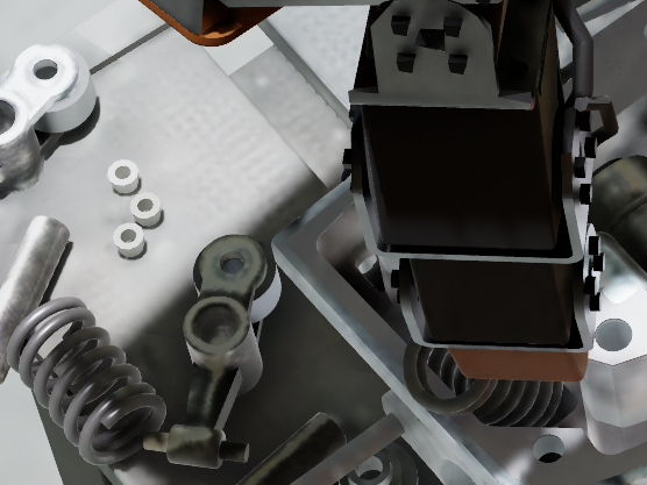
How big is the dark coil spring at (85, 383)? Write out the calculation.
True span ≈ 4.1 cm
Edges: (29, 314), (139, 448)
Span in the image = √((139 − 29)² + (448 − 314)²) = 173 px
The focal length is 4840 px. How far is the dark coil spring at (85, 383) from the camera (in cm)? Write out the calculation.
Depth = focal length × true span ÷ span in the image = 4840 × 4.1 ÷ 173 = 114.7 cm
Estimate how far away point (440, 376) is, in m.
1.076
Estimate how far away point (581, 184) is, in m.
0.910
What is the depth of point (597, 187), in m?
1.071
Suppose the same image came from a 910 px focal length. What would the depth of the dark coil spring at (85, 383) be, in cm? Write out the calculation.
Depth = focal length × true span ÷ span in the image = 910 × 4.1 ÷ 173 = 21.6 cm
